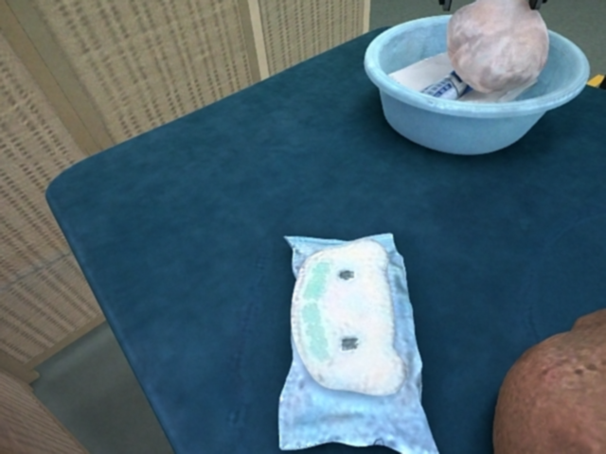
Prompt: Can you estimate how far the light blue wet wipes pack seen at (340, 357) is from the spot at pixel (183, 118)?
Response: About 0.466m.

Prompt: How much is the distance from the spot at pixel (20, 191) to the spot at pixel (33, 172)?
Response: About 0.051m.

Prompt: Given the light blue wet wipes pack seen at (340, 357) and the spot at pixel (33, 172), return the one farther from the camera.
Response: The spot at pixel (33, 172).

